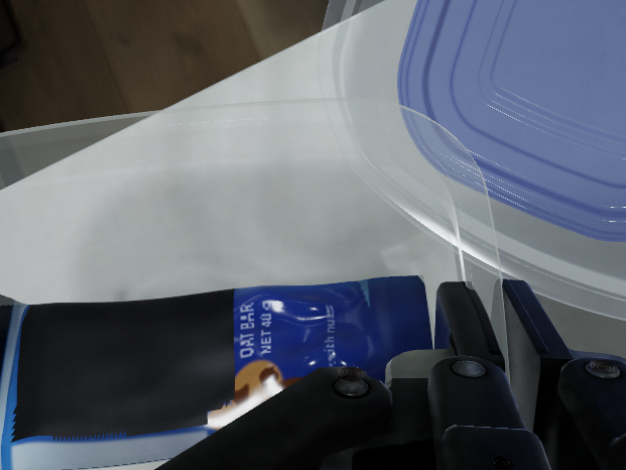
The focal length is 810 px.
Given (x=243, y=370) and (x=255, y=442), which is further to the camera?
(x=243, y=370)

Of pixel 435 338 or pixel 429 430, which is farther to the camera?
pixel 435 338

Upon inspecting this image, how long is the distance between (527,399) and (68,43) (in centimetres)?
132.2

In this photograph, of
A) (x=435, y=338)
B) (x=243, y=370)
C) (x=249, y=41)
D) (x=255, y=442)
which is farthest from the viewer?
(x=249, y=41)

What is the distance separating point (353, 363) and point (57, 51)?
4.122ft

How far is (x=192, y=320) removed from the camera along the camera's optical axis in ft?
0.72

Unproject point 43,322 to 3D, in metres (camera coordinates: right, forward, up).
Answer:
(-0.077, 0.229, -0.025)

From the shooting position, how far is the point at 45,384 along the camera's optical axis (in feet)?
0.72

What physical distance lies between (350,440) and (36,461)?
0.13m

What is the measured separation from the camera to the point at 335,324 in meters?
0.21

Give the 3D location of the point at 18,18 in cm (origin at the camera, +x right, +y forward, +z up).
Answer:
(-49.8, 135.4, 36.6)

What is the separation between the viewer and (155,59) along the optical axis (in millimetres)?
1301

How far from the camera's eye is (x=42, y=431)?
0.703ft

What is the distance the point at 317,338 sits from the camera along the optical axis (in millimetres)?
214

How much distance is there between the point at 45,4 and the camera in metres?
1.34

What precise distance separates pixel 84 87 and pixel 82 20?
0.367 feet

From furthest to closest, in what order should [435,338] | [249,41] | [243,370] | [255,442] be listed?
[249,41]
[243,370]
[435,338]
[255,442]

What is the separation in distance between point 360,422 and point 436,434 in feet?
0.03

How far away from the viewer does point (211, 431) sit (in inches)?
8.17

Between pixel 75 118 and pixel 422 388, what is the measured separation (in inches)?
50.57

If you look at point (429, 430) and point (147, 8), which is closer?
point (429, 430)

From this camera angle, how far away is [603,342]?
0.926 ft

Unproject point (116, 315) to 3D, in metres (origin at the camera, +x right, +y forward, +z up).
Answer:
(-0.055, 0.226, -0.023)
